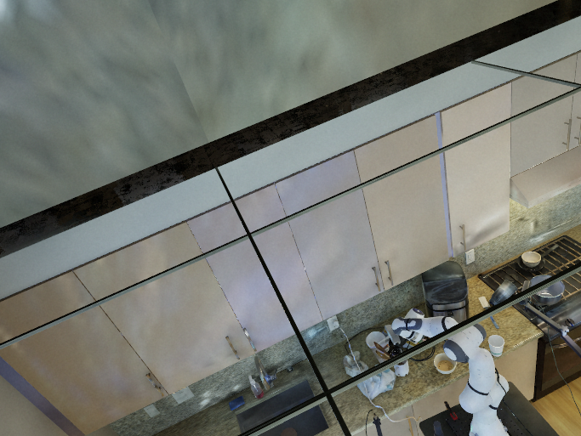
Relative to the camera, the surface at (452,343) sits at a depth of 1.89 m.
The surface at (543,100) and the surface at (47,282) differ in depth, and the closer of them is the surface at (47,282).
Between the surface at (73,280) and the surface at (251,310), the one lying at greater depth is the surface at (251,310).
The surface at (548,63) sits 2.05 m from the camera.
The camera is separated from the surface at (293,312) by 2.24 m.
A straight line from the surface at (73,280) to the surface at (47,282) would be 0.10 m long.
